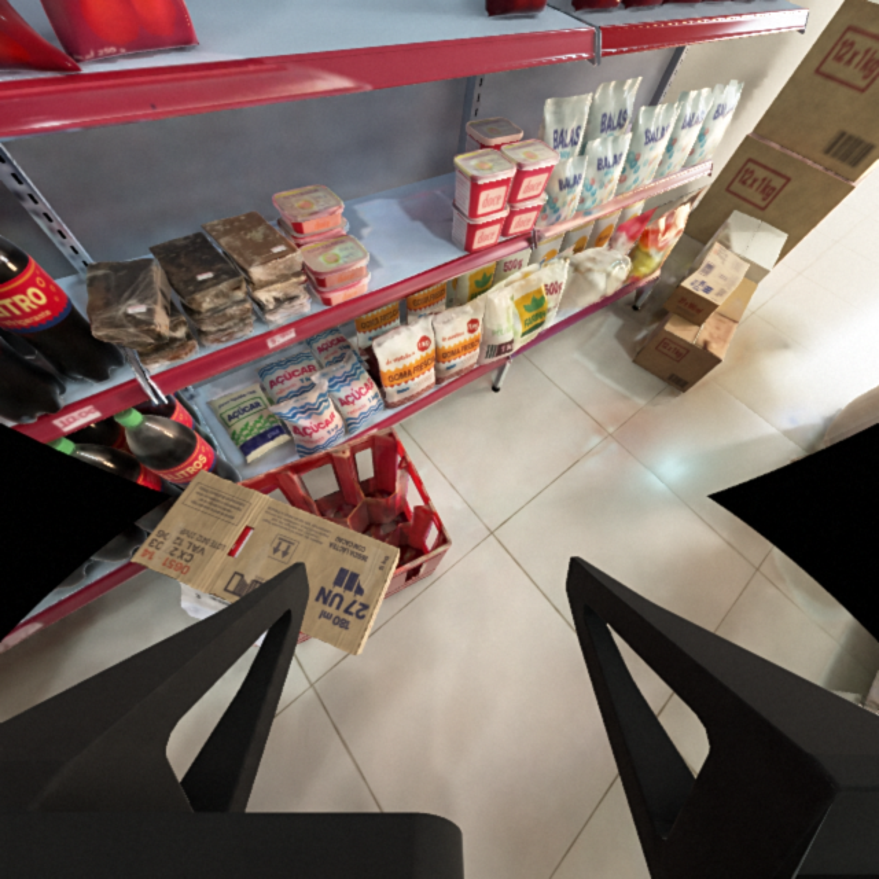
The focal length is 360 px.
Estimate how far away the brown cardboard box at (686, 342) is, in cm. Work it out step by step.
Real size ≈ 27.0 cm
Edge pixels: (658, 325), (719, 363)
Apparent size = sqrt((719 - 658)^2 + (363 - 325)^2) = 72 px
Distance = focal length * real size / apparent size = 360 * 27.0 / 72 = 135.0 cm
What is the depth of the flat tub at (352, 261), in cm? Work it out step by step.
Real size ≈ 11.7 cm
Edge pixels: (306, 269), (366, 251)
Apparent size = sqrt((366 - 306)^2 + (269 - 251)^2) = 63 px
Distance = focal length * real size / apparent size = 360 * 11.7 / 63 = 66.9 cm
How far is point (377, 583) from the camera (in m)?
0.58
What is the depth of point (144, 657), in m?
0.07
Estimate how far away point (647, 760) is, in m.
0.09
